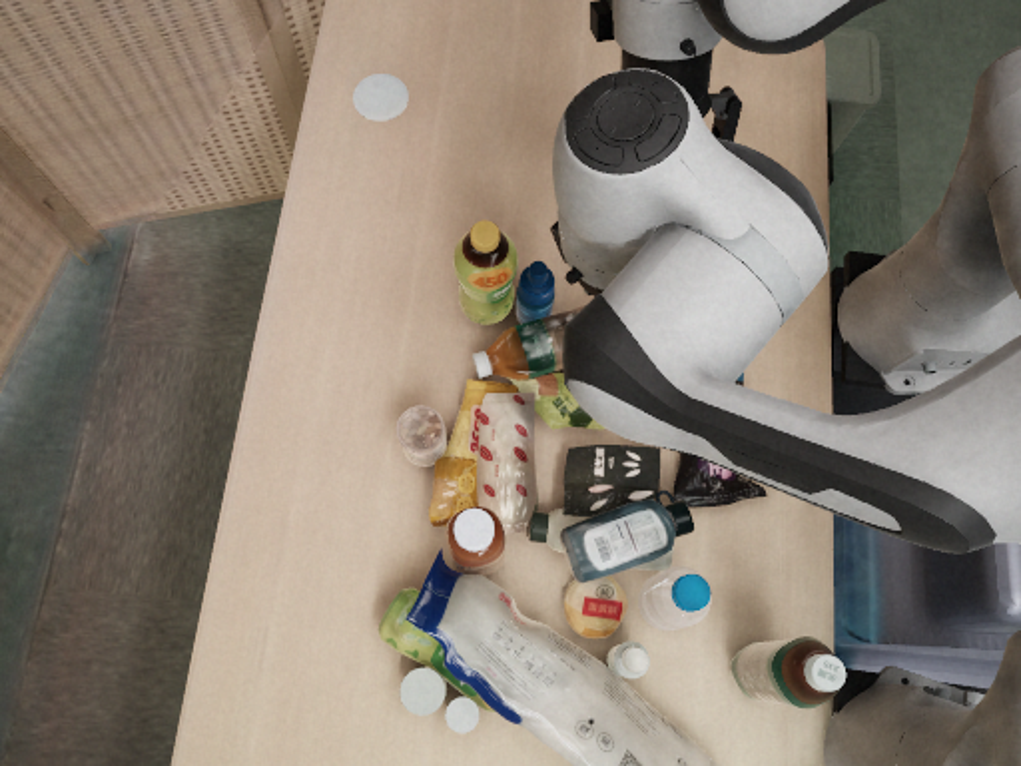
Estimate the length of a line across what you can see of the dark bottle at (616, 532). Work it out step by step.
True size ≈ 6.3 cm
Edge pixels: (609, 510), (628, 568)
Size in pixels = √((628 − 609)² + (568 − 510)²) = 61 px
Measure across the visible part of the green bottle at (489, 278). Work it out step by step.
True size ≈ 6.2 cm
Edge pixels: (457, 278), (513, 278)
Size in pixels = 513 − 457 = 56 px
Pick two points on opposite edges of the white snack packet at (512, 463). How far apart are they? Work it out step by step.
True size ≈ 6.4 cm
Edge pixels: (477, 463), (534, 463)
Size in pixels = 534 − 477 = 57 px
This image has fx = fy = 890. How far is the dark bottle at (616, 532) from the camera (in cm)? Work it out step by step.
Depth = focal length × true size ÷ size in pixels = 890 × 6.3 ÷ 61 = 91.9 cm
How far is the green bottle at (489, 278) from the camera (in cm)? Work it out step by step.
Depth = focal length × true size ÷ size in pixels = 890 × 6.2 ÷ 56 = 98.5 cm
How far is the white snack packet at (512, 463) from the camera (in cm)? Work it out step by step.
Depth = focal length × true size ÷ size in pixels = 890 × 6.4 ÷ 57 = 99.9 cm
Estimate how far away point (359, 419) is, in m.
1.051
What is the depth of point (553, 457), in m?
1.041
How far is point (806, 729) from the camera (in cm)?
95.5
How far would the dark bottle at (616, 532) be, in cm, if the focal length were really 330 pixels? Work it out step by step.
Depth = focal length × true size ÷ size in pixels = 330 × 6.3 ÷ 61 = 34.1 cm
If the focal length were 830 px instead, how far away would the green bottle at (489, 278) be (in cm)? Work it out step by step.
Depth = focal length × true size ÷ size in pixels = 830 × 6.2 ÷ 56 = 91.9 cm
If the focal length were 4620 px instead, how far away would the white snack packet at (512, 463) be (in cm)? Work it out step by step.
Depth = focal length × true size ÷ size in pixels = 4620 × 6.4 ÷ 57 = 518.7 cm
